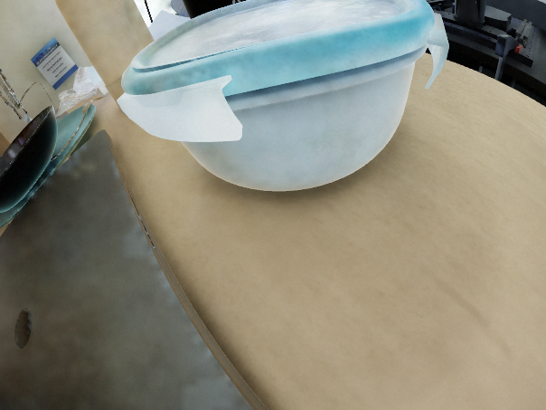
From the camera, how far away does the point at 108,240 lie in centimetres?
12.3

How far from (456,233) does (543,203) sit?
7.4cm

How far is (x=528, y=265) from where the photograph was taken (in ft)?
0.251

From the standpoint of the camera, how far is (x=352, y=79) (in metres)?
0.067

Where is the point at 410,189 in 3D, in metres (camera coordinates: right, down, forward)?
(0.072, -0.008, 0.120)

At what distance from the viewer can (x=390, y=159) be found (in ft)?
0.440

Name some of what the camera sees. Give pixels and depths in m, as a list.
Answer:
- bowl (31,148): 0.205 m

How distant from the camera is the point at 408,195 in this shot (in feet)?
0.387

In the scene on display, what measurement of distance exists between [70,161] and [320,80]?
0.884 ft

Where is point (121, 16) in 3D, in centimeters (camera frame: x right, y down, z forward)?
(-17.6, -22.4, 20.4)

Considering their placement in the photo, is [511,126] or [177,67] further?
[511,126]

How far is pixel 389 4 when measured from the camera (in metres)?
0.098

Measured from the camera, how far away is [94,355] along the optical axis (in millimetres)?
83

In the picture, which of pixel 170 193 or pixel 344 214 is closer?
pixel 344 214

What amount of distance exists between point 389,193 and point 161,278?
0.384ft

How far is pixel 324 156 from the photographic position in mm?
100

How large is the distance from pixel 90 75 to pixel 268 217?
573 mm

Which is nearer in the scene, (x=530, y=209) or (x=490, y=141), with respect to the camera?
(x=530, y=209)
